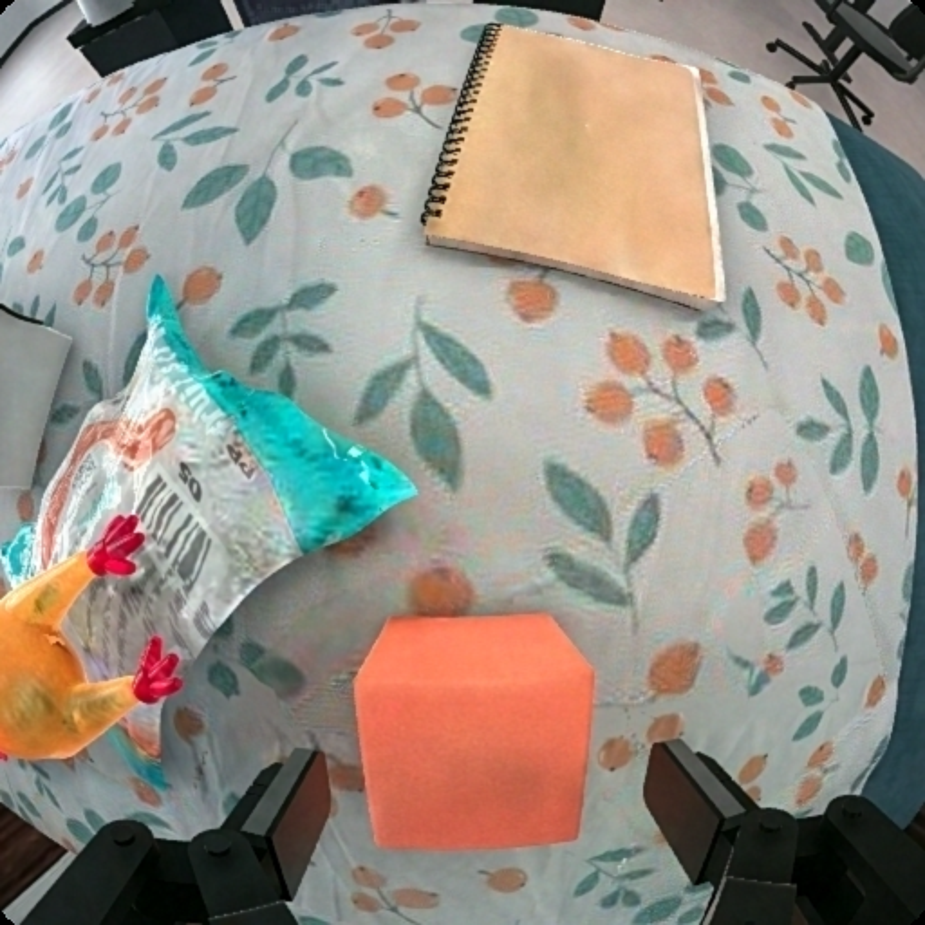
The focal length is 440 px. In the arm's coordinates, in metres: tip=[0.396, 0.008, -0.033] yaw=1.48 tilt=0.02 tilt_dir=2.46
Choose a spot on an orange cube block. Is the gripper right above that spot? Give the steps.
Orange cube block: pixel (476, 759)
Going straight down, the gripper lands at: (486, 744)
Gap right in the picture ≈ -0.003 m
Gap up in the picture ≈ -0.005 m
Picture right, in the arm's axes = (cos(yaw), sin(yaw)) = (cos(1.48), sin(1.48)) = (0.091, 0.996)
Picture up, in the arm's axes = (-sin(yaw), cos(yaw)) = (-0.996, 0.091)
Move = gap right × picture right + gap up × picture up = -0.003 × (0.091, 0.996) + (-0.005) × (-0.996, 0.091) = (0.005, -0.003) m
New position = tip + move = (0.396, 0.008) + (0.005, -0.003) = (0.401, 0.005) m
Length of the move = √(0.005² + (-0.003)²) = 0.006 m
Lined up (within 0.02 m)? 0.006 < 0.02, so yes
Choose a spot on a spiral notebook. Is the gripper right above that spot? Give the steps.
Spiral notebook: pixel (537, 114)
Going straight down, the gripper lands at: (486, 744)
Gap right in the picture ≈ 0.034 m
Gap up in the picture ≈ 0.280 m
Picture right, in the arm's axes = (cos(yaw), sin(yaw)) = (cos(1.48), sin(1.48)) = (0.091, 0.996)
Picture up, in the arm's axes = (-sin(yaw), cos(yaw)) = (-0.996, 0.091)
Move = gap right × picture right + gap up × picture up = 0.034 × (0.091, 0.996) + 0.280 × (-0.996, 0.091) = (-0.276, 0.059) m
New position = tip + move = (0.396, 0.008) + (-0.276, 0.059) = (0.120, 0.067) m
Length of the move = √((-0.276)² + 0.059²) = 0.282 m
Lined up (within 0.02 m)? 0.282 ≥ 0.02, so no
